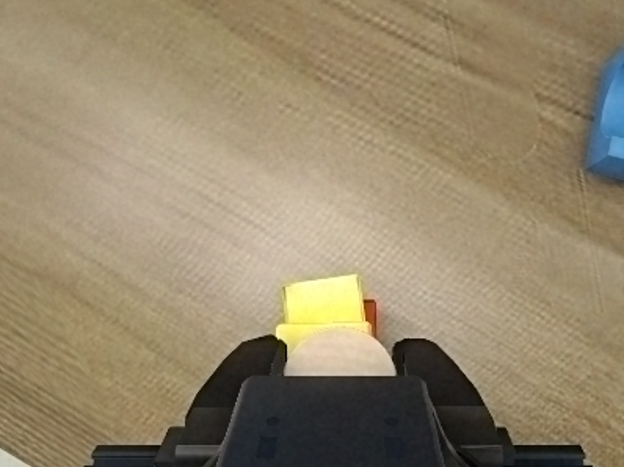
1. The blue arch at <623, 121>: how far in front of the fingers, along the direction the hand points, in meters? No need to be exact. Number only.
0.17
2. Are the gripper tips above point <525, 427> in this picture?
yes
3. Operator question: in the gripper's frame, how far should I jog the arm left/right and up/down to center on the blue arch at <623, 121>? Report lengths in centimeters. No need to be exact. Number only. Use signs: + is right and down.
15, -5
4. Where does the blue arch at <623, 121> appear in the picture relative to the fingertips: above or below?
above
